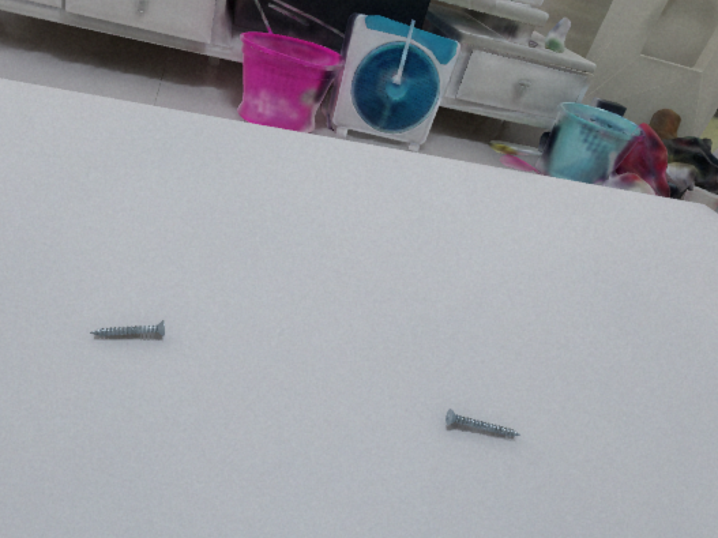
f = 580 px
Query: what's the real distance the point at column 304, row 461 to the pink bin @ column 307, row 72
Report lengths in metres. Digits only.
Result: 1.492
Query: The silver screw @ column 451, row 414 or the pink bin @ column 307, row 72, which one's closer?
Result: silver screw
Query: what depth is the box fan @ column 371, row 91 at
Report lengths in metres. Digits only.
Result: 1.770
